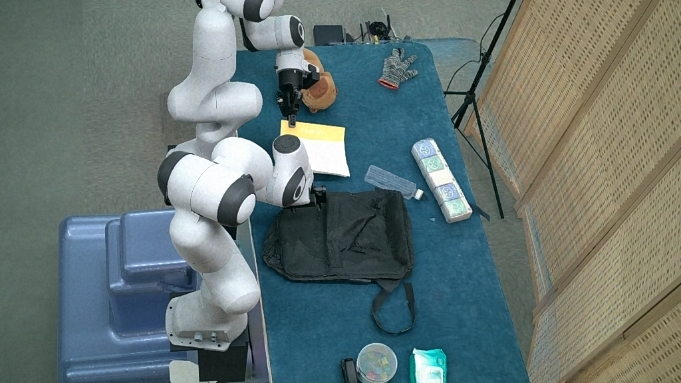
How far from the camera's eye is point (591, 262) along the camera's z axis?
2.665 m

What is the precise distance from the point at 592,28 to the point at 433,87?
1.835 ft

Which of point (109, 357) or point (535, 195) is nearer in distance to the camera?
point (109, 357)

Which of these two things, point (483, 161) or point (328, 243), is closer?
point (328, 243)

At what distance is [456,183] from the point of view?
2.519m

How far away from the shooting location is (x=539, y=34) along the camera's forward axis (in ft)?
9.572

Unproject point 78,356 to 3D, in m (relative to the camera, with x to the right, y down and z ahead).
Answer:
(-0.811, 0.510, 2.474)

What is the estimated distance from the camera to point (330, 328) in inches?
88.76

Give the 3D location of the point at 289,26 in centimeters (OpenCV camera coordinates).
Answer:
(-14.9, -48.4, 234.0)

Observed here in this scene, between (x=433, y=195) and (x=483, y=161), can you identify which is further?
(x=483, y=161)

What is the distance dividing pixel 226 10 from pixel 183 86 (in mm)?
261

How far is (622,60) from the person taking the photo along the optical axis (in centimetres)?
255.2

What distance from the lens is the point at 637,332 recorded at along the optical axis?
2073 mm

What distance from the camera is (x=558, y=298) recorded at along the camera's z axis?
114.81 inches

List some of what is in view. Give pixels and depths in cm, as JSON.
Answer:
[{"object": "light stand", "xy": [467, 99], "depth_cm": 334.8}, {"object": "clear plastic bottle", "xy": [409, 187], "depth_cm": 247.1}, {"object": "grey glove", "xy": [394, 64], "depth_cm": 277.9}, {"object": "black bag", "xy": [337, 231], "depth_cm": 235.3}]

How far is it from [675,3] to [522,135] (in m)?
1.041

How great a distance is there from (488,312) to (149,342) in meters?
1.062

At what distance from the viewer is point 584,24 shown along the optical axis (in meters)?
2.682
